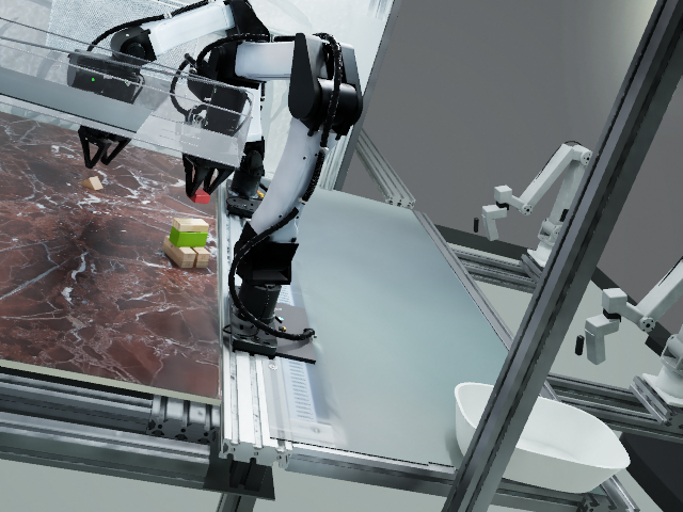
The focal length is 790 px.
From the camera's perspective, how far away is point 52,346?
1.06 m

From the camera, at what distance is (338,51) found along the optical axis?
1.09 m

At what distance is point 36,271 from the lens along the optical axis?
1.24 meters

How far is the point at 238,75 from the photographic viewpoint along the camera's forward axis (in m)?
1.28

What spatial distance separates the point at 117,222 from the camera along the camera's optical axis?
151.6 cm

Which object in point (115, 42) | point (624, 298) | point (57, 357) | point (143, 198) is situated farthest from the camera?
point (143, 198)

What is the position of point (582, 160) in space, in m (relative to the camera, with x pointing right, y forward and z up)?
(0.578, 1.901, 0.229)

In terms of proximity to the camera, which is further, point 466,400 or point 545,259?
point 545,259

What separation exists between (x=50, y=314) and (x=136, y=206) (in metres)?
0.53

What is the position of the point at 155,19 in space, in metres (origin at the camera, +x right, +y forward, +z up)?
(-0.367, 1.559, 0.465)

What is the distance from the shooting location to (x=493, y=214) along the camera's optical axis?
1915 millimetres

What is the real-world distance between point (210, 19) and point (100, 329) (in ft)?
2.42

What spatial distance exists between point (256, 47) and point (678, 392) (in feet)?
3.14

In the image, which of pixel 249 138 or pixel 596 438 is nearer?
pixel 596 438

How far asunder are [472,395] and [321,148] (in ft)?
1.40

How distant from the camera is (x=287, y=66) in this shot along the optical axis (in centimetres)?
117.9

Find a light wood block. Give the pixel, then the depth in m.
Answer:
(194,222), 1.432 m

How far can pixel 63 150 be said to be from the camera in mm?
1805
